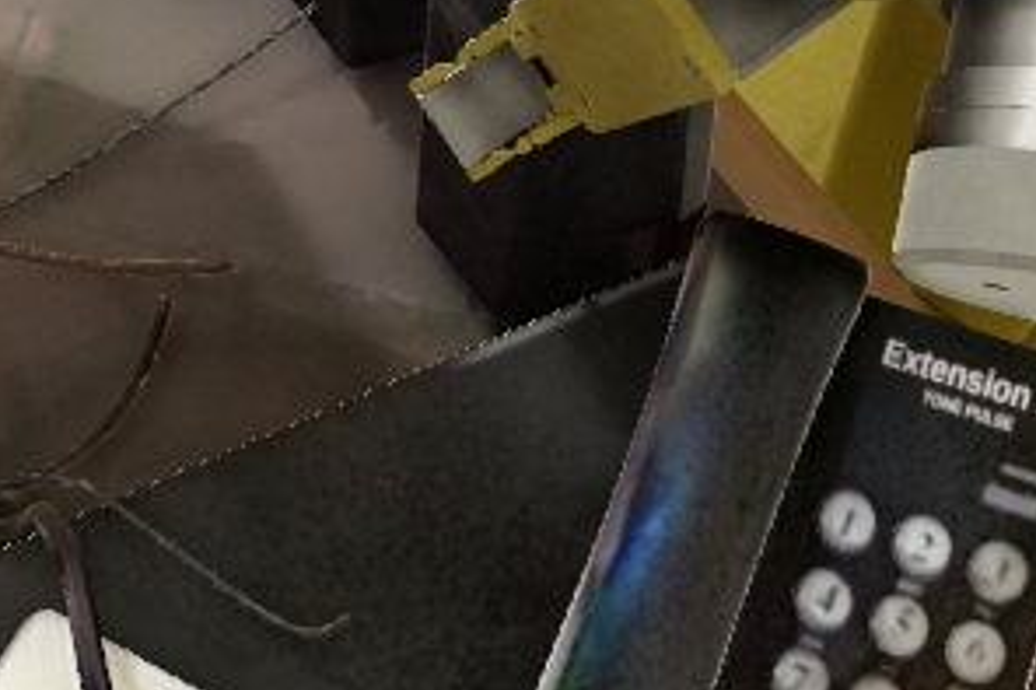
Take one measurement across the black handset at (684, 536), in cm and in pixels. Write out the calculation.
Physical size ≈ 4.2 cm
Edges: (609, 509), (755, 562)
Size in pixels = √((755 - 609)² + (562 - 509)²) = 155 px
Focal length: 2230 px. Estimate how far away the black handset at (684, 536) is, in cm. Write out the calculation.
Depth = focal length · physical size / size in pixels = 2230 · 4.2 / 155 = 60.4 cm
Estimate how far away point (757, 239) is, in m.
0.640
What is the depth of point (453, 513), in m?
0.683
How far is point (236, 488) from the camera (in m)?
0.691
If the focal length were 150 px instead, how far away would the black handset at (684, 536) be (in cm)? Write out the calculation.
Depth = focal length · physical size / size in pixels = 150 · 4.2 / 155 = 4.1 cm
